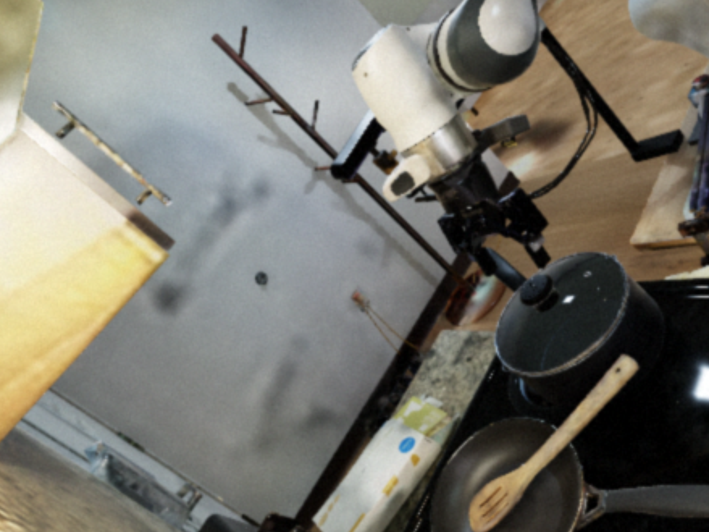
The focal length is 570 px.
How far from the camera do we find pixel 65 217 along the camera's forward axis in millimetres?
689

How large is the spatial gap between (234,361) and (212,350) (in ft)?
0.377

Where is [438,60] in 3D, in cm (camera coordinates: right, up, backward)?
(9.7, 23.8, -65.0)

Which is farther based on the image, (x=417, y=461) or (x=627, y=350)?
(x=417, y=461)

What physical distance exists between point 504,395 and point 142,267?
0.578m

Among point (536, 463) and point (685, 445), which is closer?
point (685, 445)

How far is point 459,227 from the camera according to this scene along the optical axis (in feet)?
2.591

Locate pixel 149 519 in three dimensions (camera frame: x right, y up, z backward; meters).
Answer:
(-0.312, -0.385, -0.888)

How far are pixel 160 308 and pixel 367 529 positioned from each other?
5.549ft

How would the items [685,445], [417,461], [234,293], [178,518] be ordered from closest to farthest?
[685,445]
[417,461]
[178,518]
[234,293]

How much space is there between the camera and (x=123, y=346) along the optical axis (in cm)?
234.8

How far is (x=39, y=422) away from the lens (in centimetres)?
137.3

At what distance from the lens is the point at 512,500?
0.717 metres

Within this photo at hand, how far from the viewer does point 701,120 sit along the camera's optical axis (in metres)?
1.174

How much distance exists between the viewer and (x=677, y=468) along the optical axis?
63.3cm

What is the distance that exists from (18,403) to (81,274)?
0.521 ft

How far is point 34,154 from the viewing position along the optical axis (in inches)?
26.62
